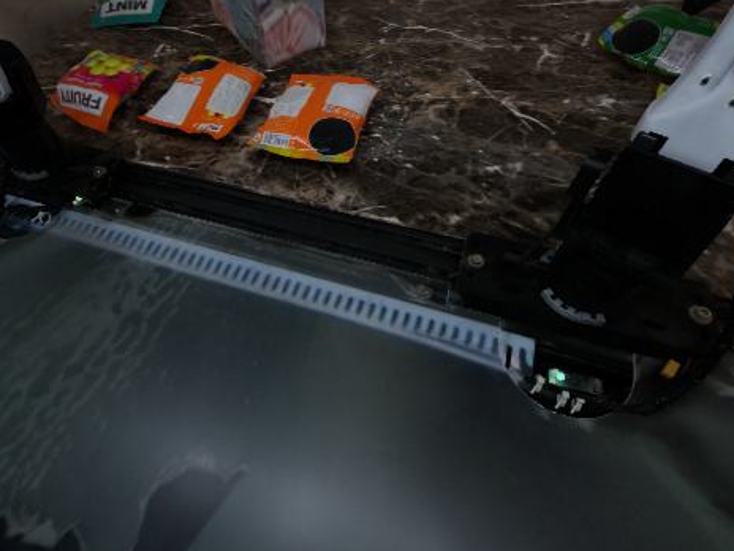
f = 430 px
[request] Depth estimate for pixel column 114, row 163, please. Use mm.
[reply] Around 474 mm
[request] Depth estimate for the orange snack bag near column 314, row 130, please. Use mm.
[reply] Around 496 mm
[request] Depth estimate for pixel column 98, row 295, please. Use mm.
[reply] Around 412 mm
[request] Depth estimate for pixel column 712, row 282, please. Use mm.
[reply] Around 442 mm
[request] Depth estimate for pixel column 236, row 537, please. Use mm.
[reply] Around 318 mm
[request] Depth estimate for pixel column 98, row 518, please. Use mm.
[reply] Around 318 mm
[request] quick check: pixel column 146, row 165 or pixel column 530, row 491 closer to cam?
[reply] Pixel column 530, row 491
